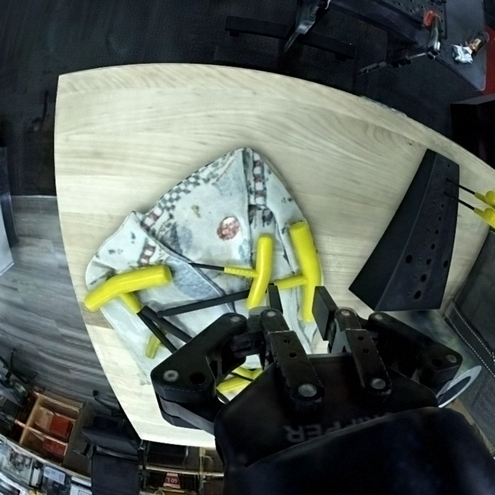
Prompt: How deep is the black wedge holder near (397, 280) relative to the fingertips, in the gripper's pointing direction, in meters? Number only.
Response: 0.068

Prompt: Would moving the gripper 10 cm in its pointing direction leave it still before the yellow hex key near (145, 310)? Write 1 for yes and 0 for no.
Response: 0

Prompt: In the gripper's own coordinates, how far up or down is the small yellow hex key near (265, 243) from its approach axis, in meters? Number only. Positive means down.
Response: -0.023

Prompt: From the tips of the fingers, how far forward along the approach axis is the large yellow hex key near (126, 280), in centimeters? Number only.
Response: 5.6

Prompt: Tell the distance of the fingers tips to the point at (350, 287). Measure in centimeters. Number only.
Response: 14.9

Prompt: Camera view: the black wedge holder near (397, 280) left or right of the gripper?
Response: right

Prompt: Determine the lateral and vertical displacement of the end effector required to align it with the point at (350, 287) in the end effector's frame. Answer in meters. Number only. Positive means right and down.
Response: [0.093, 0.042]

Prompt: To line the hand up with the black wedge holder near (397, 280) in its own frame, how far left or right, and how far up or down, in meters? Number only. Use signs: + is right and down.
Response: [0.133, 0.018]

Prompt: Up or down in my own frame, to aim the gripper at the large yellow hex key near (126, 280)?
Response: down

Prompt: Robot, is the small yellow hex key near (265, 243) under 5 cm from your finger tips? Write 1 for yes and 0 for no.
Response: 0

